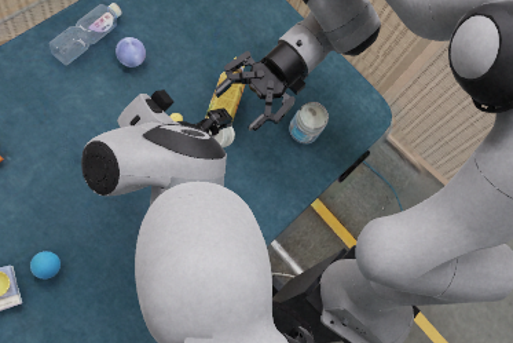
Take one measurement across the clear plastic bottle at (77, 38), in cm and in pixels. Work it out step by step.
Real size ≈ 16.1 cm
Endpoints: (54, 56), (114, 11)
Size in the image = √((114 − 54)² + (56 − 11)²) = 75 px
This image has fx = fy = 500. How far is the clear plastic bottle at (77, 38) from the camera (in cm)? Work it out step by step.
Depth = focal length × real size / size in the image = 500 × 16.1 / 75 = 107.3 cm
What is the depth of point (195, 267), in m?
0.326
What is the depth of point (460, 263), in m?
0.711
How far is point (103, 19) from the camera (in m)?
1.081
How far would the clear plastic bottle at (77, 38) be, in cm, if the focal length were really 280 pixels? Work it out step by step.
Depth = focal length × real size / size in the image = 280 × 16.1 / 75 = 60.1 cm
